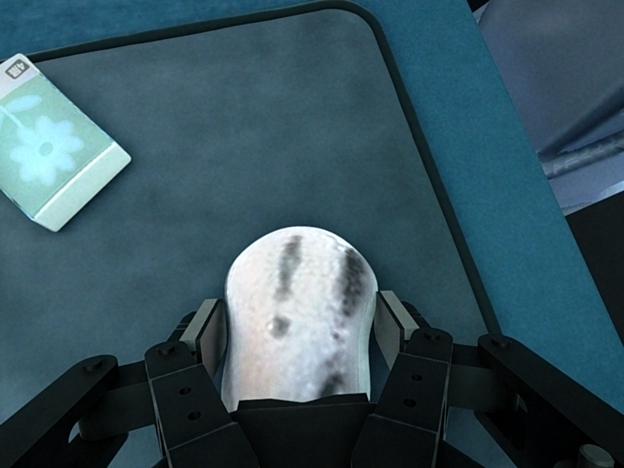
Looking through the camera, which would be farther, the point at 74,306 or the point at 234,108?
the point at 234,108

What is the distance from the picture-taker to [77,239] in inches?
6.94

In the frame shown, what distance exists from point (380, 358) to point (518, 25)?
39.5 centimetres

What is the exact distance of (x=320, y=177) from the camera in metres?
0.189

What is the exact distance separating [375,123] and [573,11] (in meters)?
0.260

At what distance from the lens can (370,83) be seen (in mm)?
204

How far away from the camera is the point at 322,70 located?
0.679ft

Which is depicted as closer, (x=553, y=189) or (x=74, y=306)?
(x=74, y=306)

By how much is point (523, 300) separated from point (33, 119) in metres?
0.265

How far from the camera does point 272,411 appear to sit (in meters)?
0.078

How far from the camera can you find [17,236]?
17.6cm

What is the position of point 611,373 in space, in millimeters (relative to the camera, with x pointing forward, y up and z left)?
(171, -69, -148)

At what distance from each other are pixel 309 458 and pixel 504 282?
156mm

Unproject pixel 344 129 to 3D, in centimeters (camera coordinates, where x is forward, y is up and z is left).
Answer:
(19.8, 6.0, -1.9)

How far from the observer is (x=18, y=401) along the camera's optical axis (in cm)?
15.5

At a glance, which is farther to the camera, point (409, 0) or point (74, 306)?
point (409, 0)

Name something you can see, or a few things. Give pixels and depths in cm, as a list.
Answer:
- green tissue pack (62, 167): 16.5 cm

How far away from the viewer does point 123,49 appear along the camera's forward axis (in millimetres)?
207
